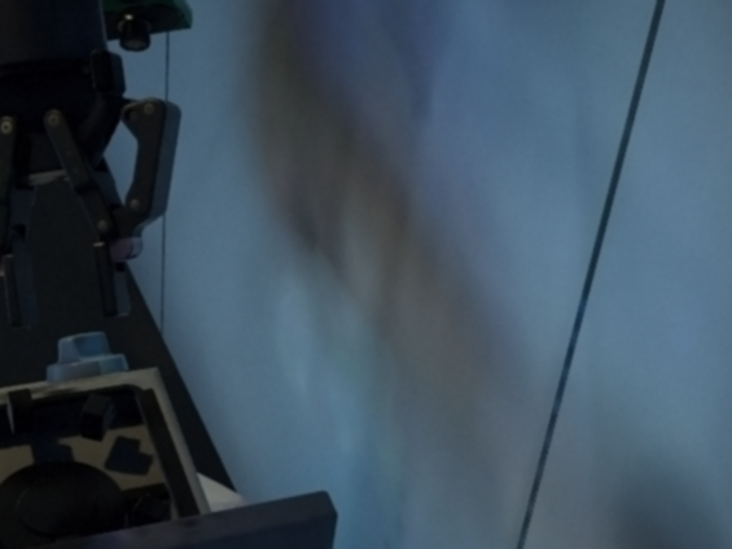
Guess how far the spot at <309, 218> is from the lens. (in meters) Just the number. 2.00
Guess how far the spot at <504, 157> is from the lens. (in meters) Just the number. 1.46
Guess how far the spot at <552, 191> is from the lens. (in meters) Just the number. 1.39
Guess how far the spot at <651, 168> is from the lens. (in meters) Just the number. 1.23
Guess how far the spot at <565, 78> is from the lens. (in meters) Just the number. 1.33
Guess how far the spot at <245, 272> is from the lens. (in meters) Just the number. 2.31
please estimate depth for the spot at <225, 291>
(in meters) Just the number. 2.43
